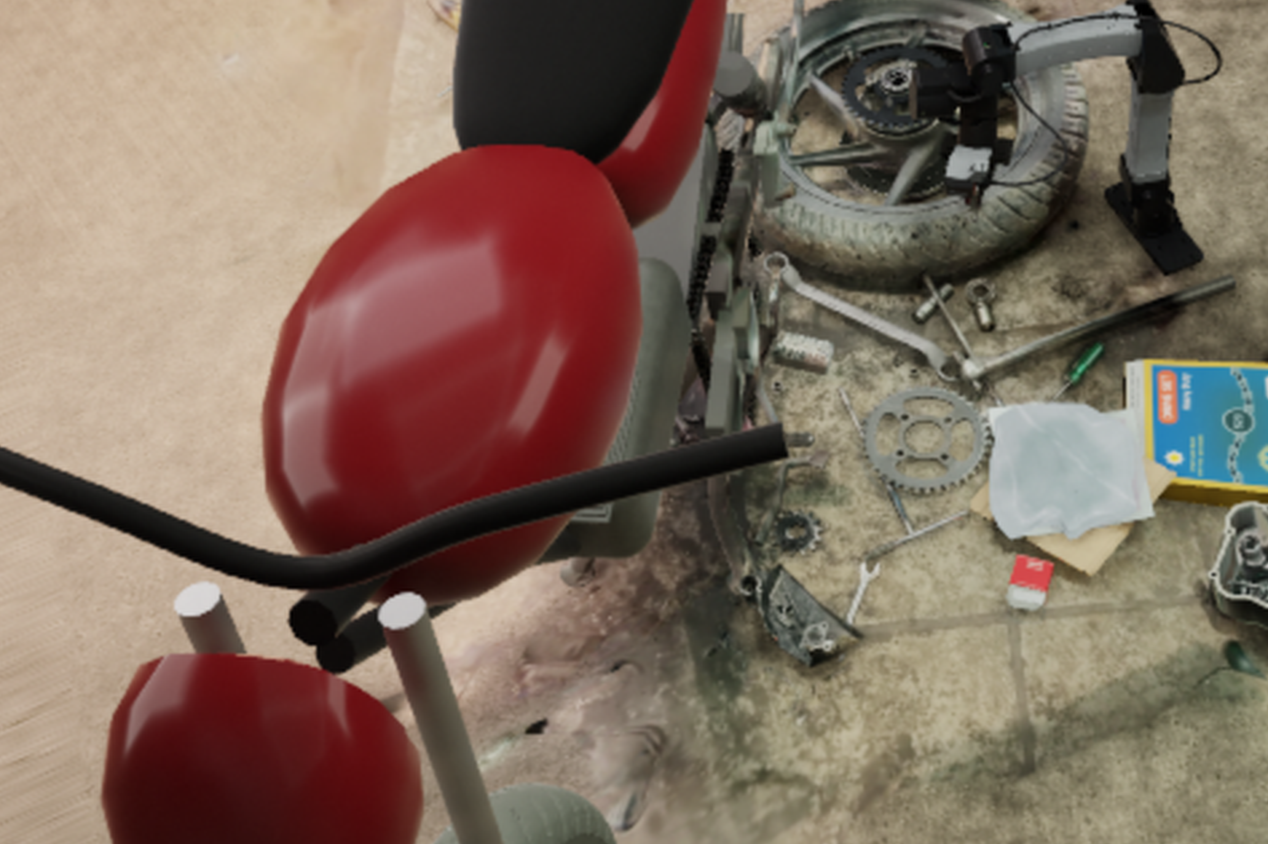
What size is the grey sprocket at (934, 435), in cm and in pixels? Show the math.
Real size ≈ 18.0 cm
Edges: (866, 455), (980, 422)
Apparent size = √((980 - 866)² + (455 - 422)²) = 119 px
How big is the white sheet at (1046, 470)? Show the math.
Real size ≈ 20.7 cm
Edges: (989, 470), (1133, 470)
Apparent size = 1133 - 989 = 144 px
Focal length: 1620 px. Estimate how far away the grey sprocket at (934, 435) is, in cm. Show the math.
Distance from the camera = focal length × real size / apparent size = 1620 × 18.0 / 119 = 245.0 cm
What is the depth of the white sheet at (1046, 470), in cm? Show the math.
Distance from the camera = focal length × real size / apparent size = 1620 × 20.7 / 144 = 232.9 cm
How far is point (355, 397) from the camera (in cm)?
132.6
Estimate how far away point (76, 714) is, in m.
2.31
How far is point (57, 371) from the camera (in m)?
2.72
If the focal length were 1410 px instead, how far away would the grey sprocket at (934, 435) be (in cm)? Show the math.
Distance from the camera = focal length × real size / apparent size = 1410 × 18.0 / 119 = 213.3 cm
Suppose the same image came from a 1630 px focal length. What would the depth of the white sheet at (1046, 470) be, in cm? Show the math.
Distance from the camera = focal length × real size / apparent size = 1630 × 20.7 / 144 = 234.3 cm
